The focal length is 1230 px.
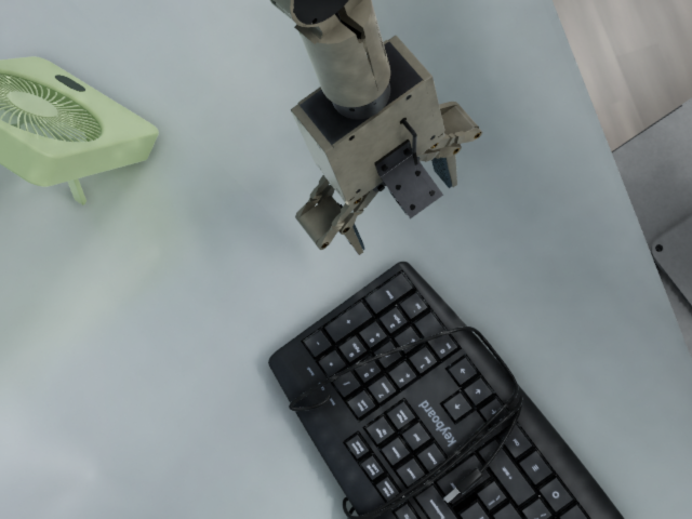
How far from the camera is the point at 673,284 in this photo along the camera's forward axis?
1.451 meters

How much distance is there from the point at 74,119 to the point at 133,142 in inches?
2.42

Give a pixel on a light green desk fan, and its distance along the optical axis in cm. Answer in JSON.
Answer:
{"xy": [27, 106], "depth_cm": 93.5}

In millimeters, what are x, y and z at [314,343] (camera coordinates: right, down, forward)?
(-24, 64, 943)

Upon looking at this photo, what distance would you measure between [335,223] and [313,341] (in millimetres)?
137

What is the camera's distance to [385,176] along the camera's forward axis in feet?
2.651

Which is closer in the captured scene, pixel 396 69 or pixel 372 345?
pixel 396 69

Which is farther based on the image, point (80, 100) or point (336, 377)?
point (80, 100)

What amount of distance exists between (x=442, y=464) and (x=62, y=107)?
1.331 ft

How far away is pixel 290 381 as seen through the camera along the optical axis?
0.940 meters

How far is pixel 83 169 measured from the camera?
3.036 ft

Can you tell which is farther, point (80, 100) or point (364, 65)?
point (80, 100)

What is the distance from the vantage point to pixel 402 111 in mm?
763

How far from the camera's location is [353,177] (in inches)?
31.16

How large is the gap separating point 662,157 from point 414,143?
2.586ft

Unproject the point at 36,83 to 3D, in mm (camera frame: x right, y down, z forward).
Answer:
(-252, -143, 996)

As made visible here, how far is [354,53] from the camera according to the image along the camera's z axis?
2.220 ft

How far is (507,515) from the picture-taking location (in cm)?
89.9
